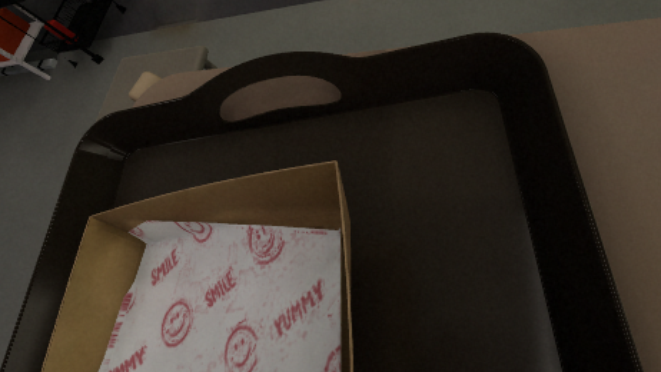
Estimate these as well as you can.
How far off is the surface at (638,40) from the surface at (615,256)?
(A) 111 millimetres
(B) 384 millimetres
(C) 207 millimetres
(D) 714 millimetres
A
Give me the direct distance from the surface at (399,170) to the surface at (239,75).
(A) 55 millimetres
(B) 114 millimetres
B
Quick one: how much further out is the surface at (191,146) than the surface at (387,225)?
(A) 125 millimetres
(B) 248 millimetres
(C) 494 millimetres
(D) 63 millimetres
D
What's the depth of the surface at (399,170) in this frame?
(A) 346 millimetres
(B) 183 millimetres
B
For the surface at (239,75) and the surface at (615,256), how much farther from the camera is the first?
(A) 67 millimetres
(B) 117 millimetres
A
